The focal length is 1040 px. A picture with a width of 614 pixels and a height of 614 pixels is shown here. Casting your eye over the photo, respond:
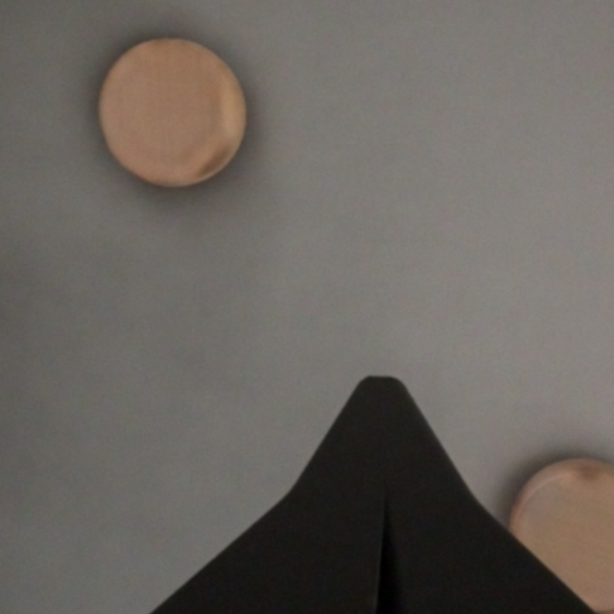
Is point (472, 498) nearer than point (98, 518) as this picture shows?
Yes

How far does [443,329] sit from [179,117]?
6.2cm

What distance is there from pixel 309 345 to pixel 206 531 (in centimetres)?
4.4

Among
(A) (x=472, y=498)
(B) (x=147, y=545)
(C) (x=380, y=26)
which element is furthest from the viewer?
(B) (x=147, y=545)

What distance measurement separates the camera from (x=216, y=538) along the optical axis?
8.18 inches

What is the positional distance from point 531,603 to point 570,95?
0.442ft

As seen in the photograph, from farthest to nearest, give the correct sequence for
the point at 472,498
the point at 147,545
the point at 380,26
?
the point at 147,545
the point at 380,26
the point at 472,498

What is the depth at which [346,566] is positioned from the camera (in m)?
0.070

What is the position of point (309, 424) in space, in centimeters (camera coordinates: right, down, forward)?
(0.1, 2.3, 20.1)

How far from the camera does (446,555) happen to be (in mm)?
72

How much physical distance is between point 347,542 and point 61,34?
0.153 m

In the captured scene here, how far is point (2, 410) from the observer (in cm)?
21.4

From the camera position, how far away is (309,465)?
0.289ft

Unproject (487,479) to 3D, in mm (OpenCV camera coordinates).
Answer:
(34, 33, 195)

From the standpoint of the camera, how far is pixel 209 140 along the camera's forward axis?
0.613 ft

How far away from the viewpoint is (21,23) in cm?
20.2

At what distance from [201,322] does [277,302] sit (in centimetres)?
1.6

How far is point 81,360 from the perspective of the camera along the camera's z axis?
20.9 cm

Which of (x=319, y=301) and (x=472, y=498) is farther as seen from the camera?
(x=319, y=301)

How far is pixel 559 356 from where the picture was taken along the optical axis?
0.622ft

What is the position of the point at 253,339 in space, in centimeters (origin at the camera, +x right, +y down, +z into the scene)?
(-1.0, 0.6, 20.1)

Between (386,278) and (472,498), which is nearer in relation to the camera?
(472,498)

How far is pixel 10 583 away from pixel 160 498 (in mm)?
39
